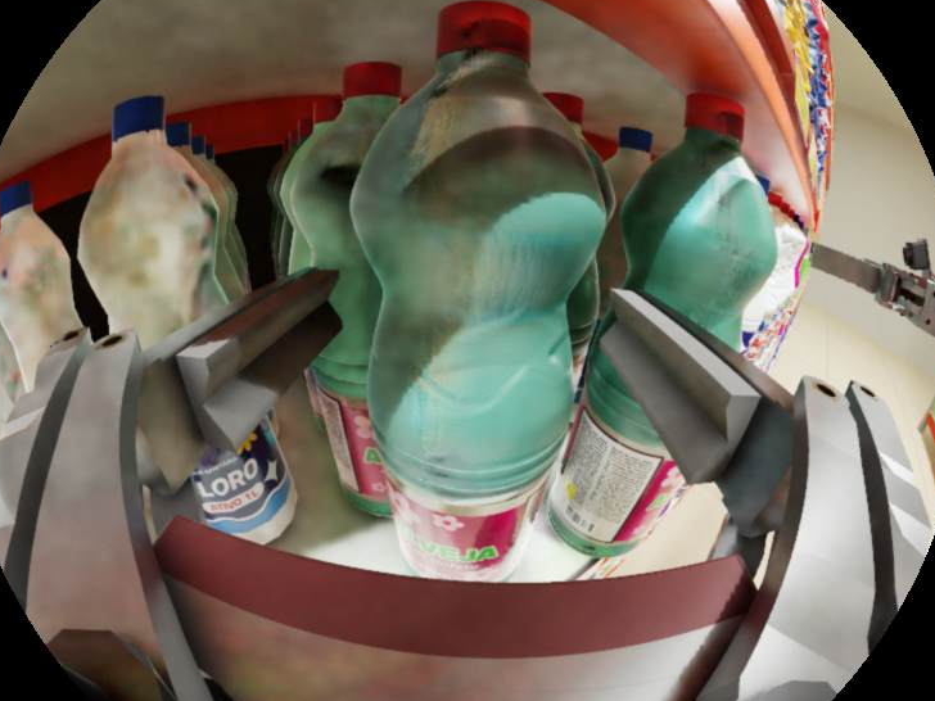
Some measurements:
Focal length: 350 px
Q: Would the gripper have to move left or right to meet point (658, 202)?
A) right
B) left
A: A
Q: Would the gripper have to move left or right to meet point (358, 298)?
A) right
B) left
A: B
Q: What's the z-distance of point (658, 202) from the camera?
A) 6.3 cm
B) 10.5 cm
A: B
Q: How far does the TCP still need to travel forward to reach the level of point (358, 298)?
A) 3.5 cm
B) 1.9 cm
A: B
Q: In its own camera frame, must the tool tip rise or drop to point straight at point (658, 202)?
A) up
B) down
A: A
